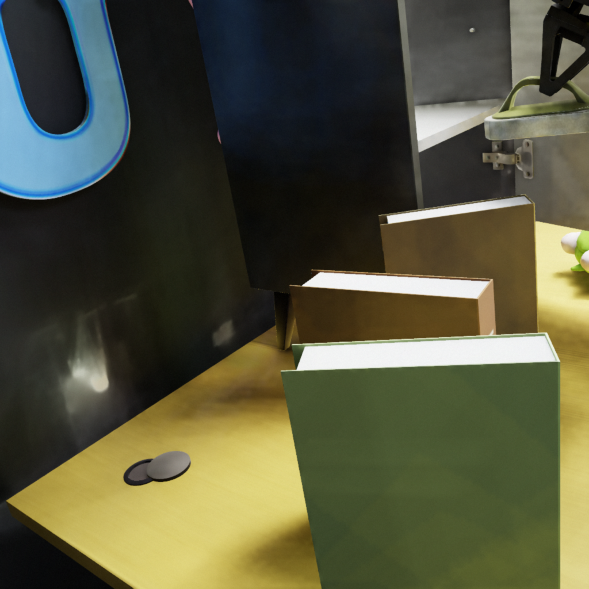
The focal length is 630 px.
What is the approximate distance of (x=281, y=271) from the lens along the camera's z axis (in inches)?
37.60

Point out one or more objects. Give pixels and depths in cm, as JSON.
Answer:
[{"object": "green scrubber", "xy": [574, 121], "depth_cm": 66.0}]

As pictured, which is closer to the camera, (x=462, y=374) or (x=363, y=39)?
(x=462, y=374)

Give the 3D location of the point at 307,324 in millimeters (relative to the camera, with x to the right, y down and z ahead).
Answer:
(12, 27, 572)

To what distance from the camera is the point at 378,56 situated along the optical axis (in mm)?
719

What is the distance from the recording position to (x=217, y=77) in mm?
885

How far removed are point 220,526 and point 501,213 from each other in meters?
0.459

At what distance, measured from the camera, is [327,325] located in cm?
56.0

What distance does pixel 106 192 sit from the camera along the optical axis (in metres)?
0.930

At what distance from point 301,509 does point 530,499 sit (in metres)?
0.325

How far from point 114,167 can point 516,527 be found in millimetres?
729

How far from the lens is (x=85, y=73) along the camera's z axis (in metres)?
0.862

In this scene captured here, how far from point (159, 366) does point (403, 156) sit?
55.3 cm

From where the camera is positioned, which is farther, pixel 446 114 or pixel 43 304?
pixel 446 114

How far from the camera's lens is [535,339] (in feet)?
1.325

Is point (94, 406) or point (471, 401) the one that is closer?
point (471, 401)

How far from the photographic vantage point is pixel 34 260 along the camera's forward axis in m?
0.836

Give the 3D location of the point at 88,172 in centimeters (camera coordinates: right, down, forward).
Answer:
(-28.8, -17.0, 87.7)
